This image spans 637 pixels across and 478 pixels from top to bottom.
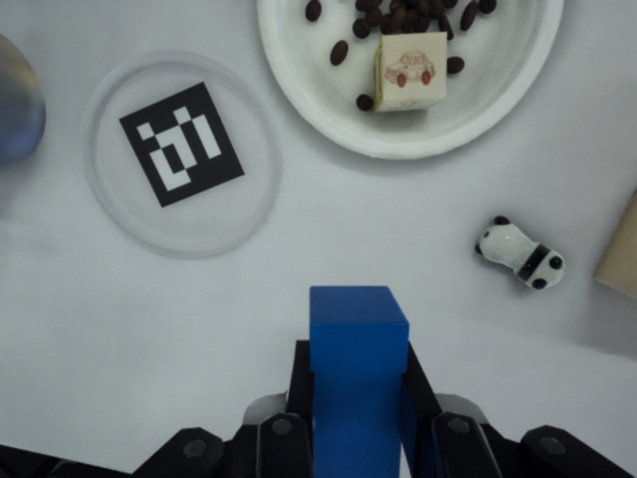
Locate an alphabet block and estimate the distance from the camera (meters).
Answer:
(413, 87), 0.168 meters

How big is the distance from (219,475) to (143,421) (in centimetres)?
22.3

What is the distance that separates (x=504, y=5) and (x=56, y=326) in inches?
13.10

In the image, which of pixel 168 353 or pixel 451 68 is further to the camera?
pixel 168 353

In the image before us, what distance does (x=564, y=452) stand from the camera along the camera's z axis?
75mm

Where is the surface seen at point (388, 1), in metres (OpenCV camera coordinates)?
(0.037, -0.126, 0.188)

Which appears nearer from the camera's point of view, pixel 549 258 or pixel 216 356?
pixel 549 258

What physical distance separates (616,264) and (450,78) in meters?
0.15

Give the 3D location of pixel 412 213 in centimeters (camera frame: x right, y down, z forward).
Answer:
(5.8, -1.6, 21.7)

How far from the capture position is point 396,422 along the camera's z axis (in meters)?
0.11

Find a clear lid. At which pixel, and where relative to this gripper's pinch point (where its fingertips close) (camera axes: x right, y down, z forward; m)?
(173, 173), offset (-0.098, -0.084, 0.082)

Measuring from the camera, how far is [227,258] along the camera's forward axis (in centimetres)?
22.5

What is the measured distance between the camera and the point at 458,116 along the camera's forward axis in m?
0.19

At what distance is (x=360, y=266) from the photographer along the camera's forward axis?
0.739 ft

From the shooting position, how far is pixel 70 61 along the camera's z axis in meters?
0.20

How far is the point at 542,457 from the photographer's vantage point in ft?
0.24

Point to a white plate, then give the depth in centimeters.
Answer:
(472, 93), 19.5 centimeters

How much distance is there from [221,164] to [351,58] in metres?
0.10

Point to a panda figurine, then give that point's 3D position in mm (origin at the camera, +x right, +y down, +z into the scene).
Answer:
(541,260), at (129, 12, 205)

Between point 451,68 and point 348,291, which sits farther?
point 451,68

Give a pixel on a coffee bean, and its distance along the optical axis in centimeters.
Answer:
(465, 17), 18.4 centimeters

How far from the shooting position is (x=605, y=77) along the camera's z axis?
197 millimetres
